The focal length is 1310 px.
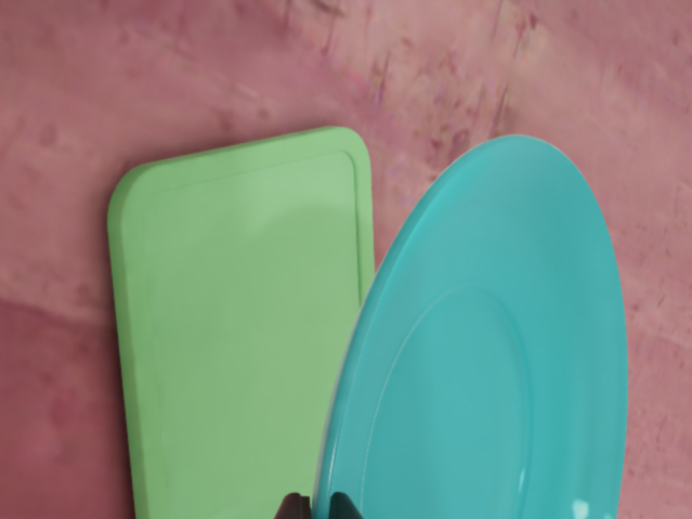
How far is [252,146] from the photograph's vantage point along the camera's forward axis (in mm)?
322

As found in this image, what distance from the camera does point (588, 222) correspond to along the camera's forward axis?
0.212 m

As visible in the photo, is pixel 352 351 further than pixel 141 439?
No

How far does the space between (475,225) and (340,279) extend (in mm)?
168

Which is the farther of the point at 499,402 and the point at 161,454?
the point at 161,454

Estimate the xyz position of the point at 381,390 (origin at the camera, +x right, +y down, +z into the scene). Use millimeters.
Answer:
(5, 17, 172)

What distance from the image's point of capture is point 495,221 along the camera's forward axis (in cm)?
19.4

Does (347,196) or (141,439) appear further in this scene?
(347,196)

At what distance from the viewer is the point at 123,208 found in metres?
0.292

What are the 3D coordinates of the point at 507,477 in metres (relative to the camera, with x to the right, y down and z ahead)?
(0.026, 0.035, 0.210)

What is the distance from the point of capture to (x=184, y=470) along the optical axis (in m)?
0.318

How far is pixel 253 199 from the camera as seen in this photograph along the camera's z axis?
0.326 metres

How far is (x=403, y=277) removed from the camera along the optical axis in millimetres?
172

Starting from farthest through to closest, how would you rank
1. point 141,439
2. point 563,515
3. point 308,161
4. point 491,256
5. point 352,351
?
point 308,161
point 141,439
point 563,515
point 491,256
point 352,351

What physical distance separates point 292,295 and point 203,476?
0.173 feet

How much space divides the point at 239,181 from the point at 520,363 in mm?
128

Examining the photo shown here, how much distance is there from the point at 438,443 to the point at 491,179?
0.126 ft

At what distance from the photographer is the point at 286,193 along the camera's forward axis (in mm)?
335

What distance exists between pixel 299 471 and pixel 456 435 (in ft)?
0.537

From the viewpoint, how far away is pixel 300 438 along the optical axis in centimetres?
35.0

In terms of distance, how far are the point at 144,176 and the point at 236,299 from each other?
4.5cm

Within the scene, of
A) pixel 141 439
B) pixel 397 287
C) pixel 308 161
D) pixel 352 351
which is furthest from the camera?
pixel 308 161

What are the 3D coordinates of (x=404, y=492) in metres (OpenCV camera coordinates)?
(0.008, 0.032, 0.181)
